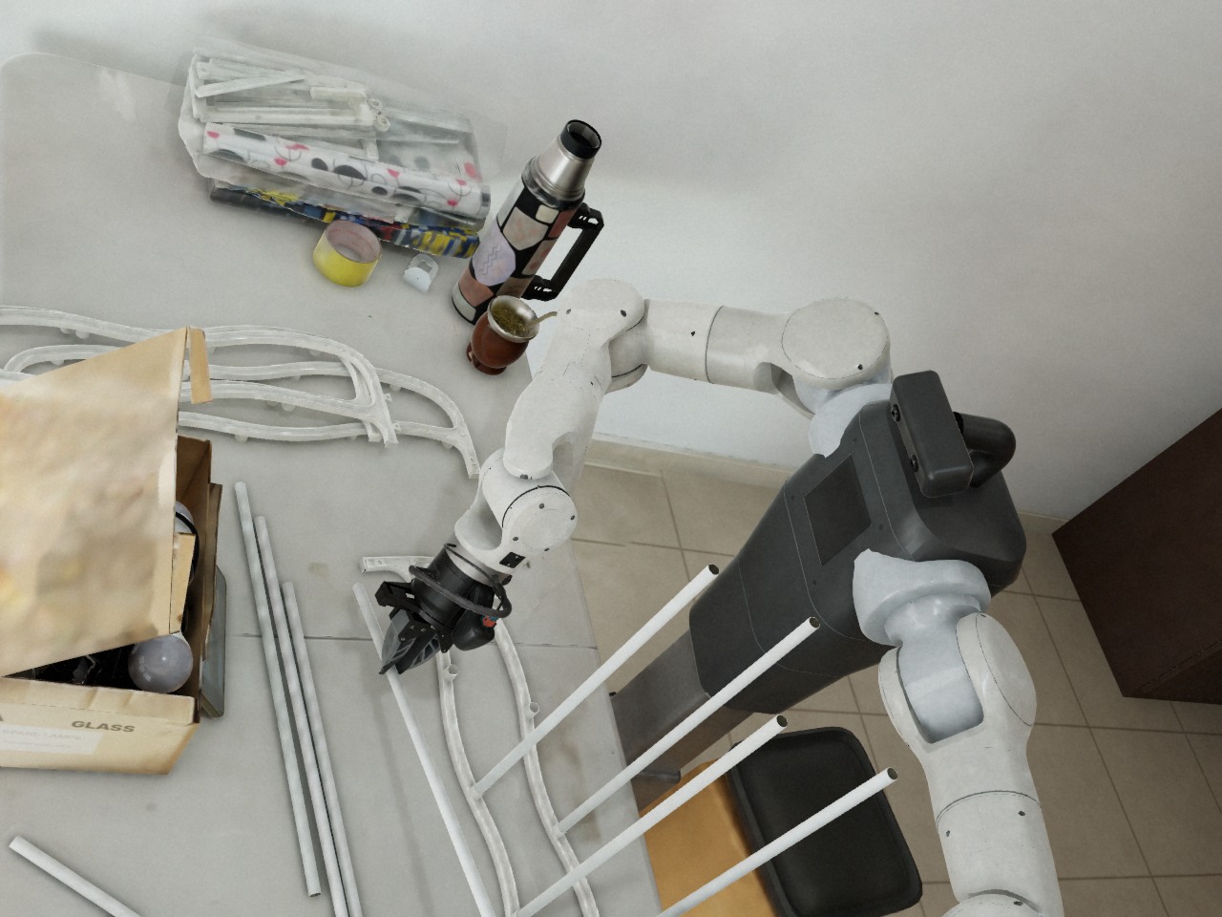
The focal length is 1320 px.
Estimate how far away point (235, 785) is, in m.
1.357
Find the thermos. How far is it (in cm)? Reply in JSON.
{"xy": [538, 183], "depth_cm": 175.7}
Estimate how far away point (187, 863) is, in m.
1.287
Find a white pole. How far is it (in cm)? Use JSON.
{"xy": [442, 794], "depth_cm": 130.4}
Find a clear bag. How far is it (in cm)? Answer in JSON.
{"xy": [228, 135], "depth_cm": 171.5}
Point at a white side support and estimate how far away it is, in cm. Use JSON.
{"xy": [507, 875], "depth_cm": 144.4}
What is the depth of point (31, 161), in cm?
169.9
